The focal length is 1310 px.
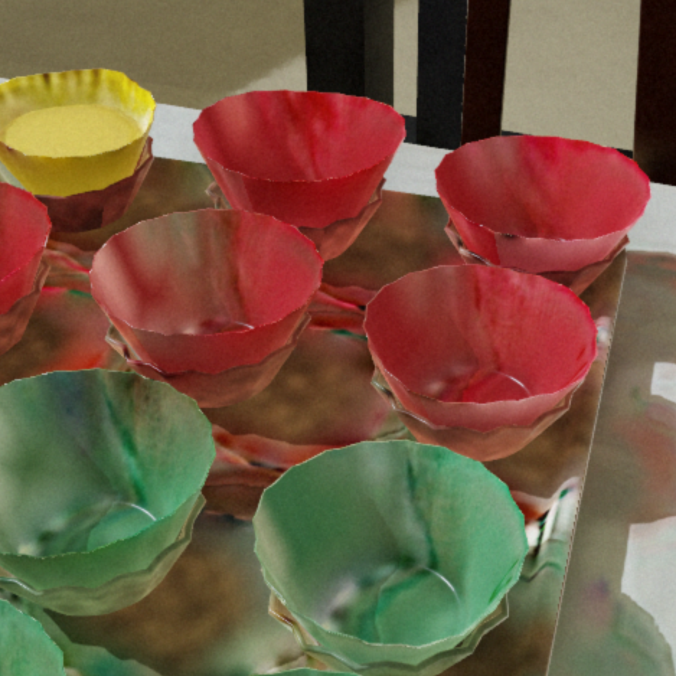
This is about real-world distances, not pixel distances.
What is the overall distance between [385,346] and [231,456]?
1.36 inches

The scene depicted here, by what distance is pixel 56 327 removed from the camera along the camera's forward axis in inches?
10.68

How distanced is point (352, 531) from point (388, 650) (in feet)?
0.114

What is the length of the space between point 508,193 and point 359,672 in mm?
135

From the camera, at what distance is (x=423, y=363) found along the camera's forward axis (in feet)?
0.821

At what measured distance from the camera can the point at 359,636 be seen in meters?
0.201

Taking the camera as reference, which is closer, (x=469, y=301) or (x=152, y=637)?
(x=152, y=637)

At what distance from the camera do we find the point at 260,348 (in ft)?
0.780

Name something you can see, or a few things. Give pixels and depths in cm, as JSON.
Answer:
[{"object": "filled baking cup", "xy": [110, 120], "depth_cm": 30.4}, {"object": "red baking cup", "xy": [349, 139], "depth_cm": 29.6}]

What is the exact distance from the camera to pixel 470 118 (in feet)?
2.469

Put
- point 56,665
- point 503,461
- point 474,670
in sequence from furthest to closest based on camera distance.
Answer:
1. point 503,461
2. point 474,670
3. point 56,665

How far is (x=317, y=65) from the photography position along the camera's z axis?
1.078 meters

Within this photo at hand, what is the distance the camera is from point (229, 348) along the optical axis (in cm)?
23.4

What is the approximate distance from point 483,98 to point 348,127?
466 millimetres

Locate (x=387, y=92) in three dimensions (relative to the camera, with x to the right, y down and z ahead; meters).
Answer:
(0.043, -0.211, 1.140)

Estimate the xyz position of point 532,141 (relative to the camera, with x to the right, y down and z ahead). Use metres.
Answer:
(0.042, -0.042, 0.284)

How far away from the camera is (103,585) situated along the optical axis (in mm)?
197
